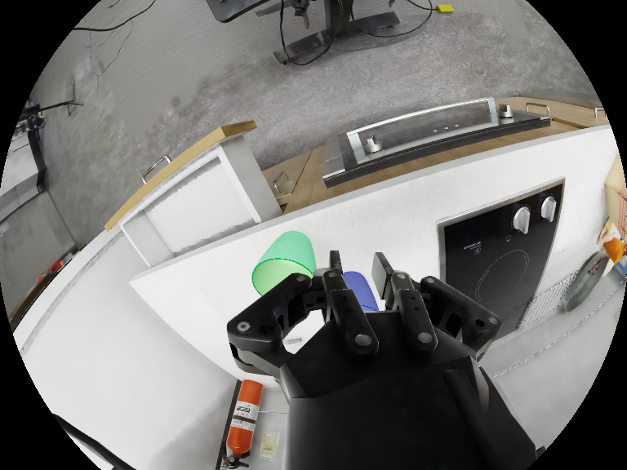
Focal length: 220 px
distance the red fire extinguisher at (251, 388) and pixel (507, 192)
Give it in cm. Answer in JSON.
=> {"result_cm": 88.8}
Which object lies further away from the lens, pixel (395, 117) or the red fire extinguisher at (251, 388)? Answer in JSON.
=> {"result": "red fire extinguisher at (251, 388)"}
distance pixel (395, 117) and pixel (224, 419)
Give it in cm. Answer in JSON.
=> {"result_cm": 112.2}
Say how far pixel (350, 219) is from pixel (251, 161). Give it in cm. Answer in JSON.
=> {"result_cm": 24.0}
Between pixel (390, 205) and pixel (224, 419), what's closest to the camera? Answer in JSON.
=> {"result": "pixel (390, 205)"}
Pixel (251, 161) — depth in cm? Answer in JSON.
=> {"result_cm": 40.0}
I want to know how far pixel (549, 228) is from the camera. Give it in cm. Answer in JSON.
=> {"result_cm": 24.0}
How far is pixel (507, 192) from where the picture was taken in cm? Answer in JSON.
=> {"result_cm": 23.2}
